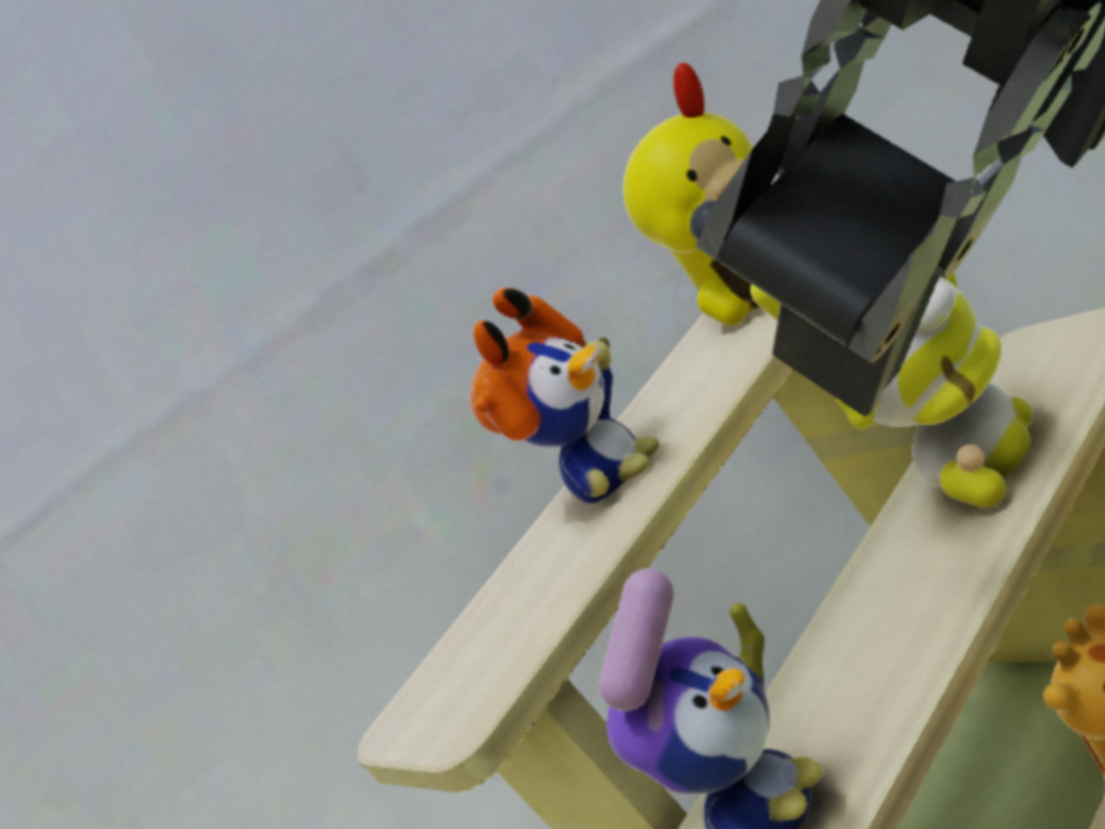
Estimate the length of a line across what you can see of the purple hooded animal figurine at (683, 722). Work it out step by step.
Real span ≈ 3.2 cm
Endpoints: (615, 752), (765, 687)
Span in pixels = √((765 - 615)² + (752 - 687)²) = 163 px
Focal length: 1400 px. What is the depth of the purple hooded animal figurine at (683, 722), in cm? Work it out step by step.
Distance from the camera = focal length · real span / span in pixels = 1400 · 3.2 / 163 = 27.5 cm
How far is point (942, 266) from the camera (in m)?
0.214
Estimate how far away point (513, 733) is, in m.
0.289
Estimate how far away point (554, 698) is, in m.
0.300
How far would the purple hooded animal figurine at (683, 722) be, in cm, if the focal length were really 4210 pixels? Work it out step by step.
Distance from the camera = focal length · real span / span in pixels = 4210 · 3.2 / 163 = 82.7 cm
